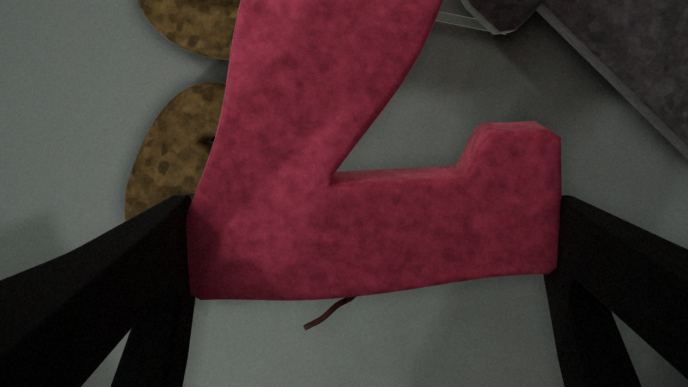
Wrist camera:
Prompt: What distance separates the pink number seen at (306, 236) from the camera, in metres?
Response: about 0.116 metres

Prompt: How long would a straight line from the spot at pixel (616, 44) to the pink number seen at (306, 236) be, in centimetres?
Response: about 6.8 centimetres

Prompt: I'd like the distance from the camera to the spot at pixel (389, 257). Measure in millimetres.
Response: about 117 millimetres

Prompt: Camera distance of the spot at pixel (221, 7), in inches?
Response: about 6.1 inches

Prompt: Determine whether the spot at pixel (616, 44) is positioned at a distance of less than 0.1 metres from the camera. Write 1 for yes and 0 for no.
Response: 0

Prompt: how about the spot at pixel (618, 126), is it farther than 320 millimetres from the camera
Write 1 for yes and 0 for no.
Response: 0

